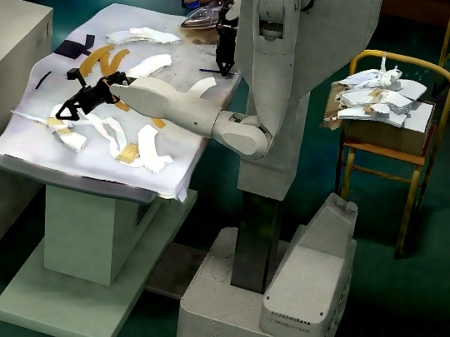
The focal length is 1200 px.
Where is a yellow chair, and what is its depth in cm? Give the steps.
Position in the image: (394, 155)
Edges: (339, 139), (432, 166)
Size in the image = √((432 - 339)² + (166 - 139)²) = 97 px
True size ≈ 39.2 cm
Distance from the camera = focal length · true size / size in the image = 1200 · 39.2 / 97 = 484.9 cm
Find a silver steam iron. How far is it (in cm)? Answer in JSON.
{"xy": [203, 21], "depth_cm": 444.2}
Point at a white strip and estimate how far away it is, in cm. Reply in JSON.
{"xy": [99, 126], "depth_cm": 383.6}
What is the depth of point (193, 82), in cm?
413.1
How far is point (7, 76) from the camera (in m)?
4.216
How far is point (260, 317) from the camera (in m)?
3.926
